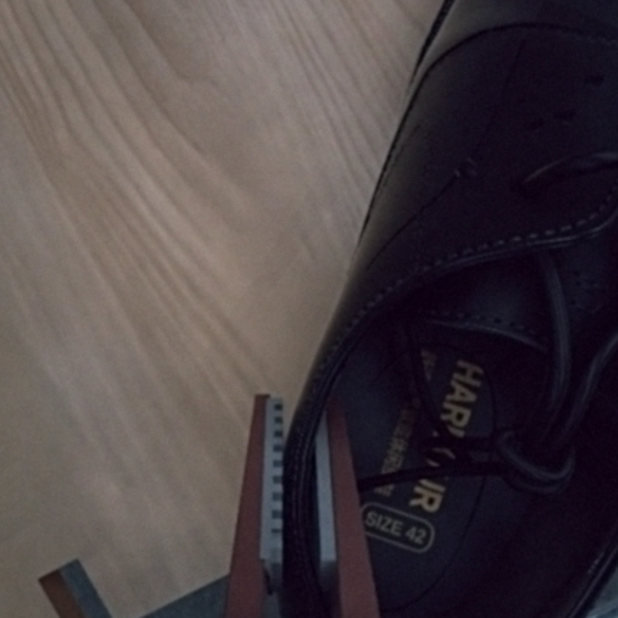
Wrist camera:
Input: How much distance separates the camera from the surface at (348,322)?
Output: about 9.9 cm
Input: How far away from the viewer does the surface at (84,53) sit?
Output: about 21.5 cm
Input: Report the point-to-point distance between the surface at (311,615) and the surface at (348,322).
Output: about 6.1 cm
